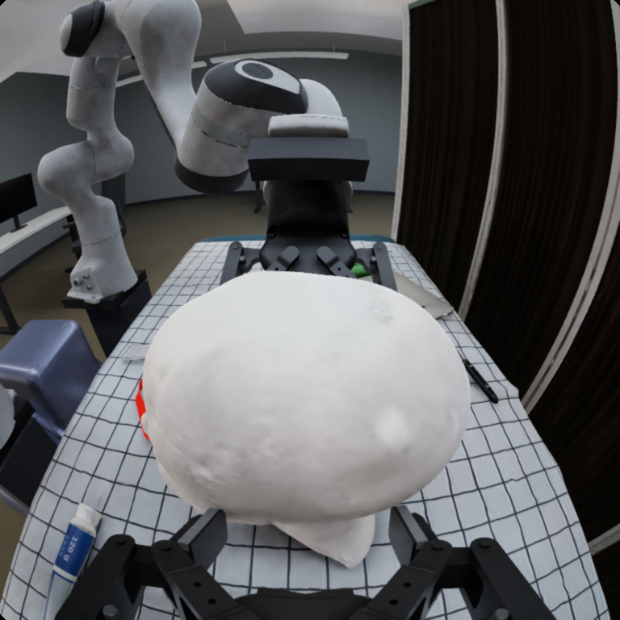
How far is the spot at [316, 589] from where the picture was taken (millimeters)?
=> Looks like 200 millimeters.
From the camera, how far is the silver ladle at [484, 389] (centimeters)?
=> That's 40.4 centimeters.
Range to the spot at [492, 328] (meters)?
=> 0.863 meters, roughly.
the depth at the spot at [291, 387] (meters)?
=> Roughly 0.093 meters from the viewpoint.
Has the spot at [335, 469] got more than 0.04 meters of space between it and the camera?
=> Yes
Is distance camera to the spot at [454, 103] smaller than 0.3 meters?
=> No
